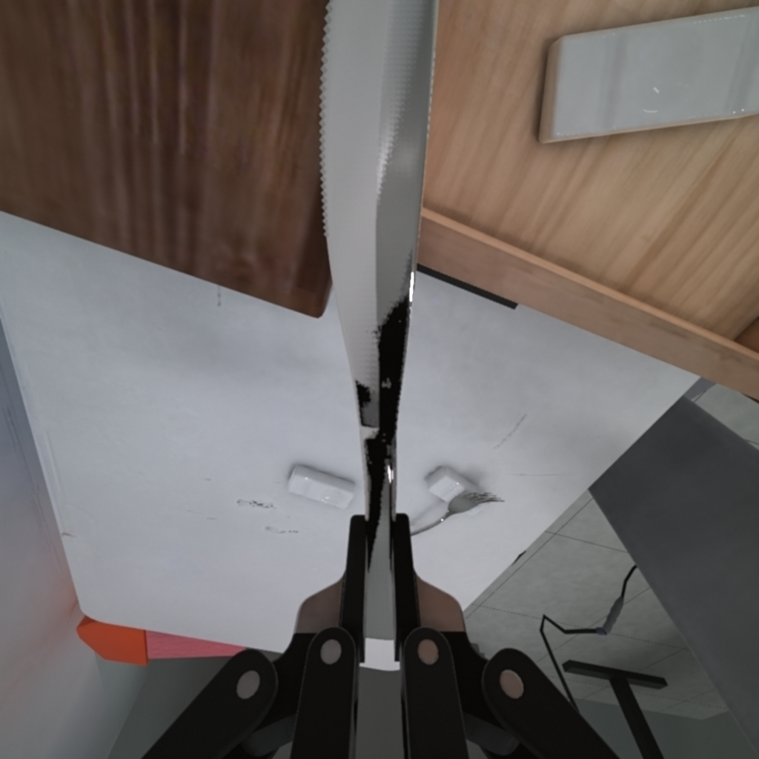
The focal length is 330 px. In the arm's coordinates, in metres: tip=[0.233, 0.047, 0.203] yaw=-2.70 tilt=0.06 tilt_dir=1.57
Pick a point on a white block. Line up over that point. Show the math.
White block: pixel (687, 58)
Spot straight below the gripper: (384, 336)
Gap right in the picture: about 0.135 m
Gap up in the picture: about 0.160 m
Picture right, in the arm's axes = (cos(yaw), sin(yaw)) = (cos(-2.70), sin(-2.70)) = (-0.904, -0.427)
Picture up, in the arm's axes = (-sin(yaw), cos(yaw)) = (0.427, -0.904)
Move = gap right * picture right + gap up * picture up = 0.135 * (-0.904, -0.427) + 0.160 * (0.427, -0.904) = (-0.054, -0.202) m
Target = tip + move = (0.233, 0.047) + (-0.054, -0.202) = (0.179, -0.155) m
Distance to move = sqrt((-0.054)^2 + (-0.202)^2) = 0.209 m
Lined up before moving (within 0.02 m)? 0.209 >= 0.02, so no
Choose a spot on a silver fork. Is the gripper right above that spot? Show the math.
Silver fork: pixel (453, 508)
Spot straight below the gripper: (384, 336)
Gap right in the picture: about 0.076 m
Gap up in the picture: about -0.197 m
Picture right, in the arm's axes = (cos(yaw), sin(yaw)) = (cos(-2.70), sin(-2.70)) = (-0.904, -0.427)
Picture up, in the arm's axes = (-sin(yaw), cos(yaw)) = (0.427, -0.904)
Move = gap right * picture right + gap up * picture up = 0.076 * (-0.904, -0.427) + (-0.197) * (0.427, -0.904) = (-0.153, 0.146) m
Target = tip + move = (0.233, 0.047) + (-0.153, 0.146) = (0.080, 0.193) m
Distance to move = sqrt((-0.153)^2 + 0.146^2) = 0.211 m
Lined up (within 0.02 m)? 0.211 >= 0.02, so no
